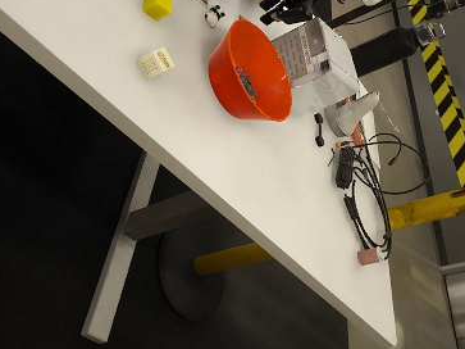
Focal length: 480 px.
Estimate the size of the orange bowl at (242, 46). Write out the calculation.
Actual size ≈ 14.4 cm
Edges: (226, 34), (269, 120)
Apparent size = √((269 − 226)² + (120 − 34)²) = 96 px
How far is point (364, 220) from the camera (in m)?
1.08
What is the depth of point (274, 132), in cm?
86.9
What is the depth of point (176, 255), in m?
1.61
